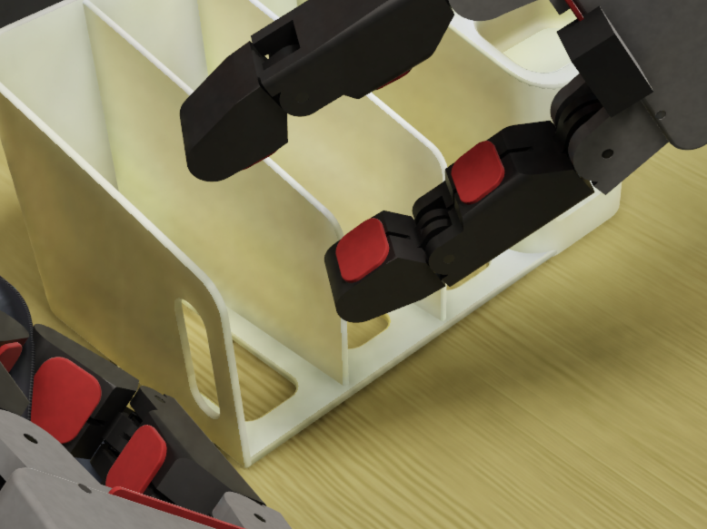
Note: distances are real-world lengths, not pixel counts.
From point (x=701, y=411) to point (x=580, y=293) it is 13 cm.
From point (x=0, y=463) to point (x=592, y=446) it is 47 cm.
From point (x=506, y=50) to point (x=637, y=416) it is 26 cm.
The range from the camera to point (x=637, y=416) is 89 cm.
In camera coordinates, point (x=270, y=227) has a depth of 89 cm.
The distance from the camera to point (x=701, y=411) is 90 cm.
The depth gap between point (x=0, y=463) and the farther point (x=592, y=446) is 39 cm.
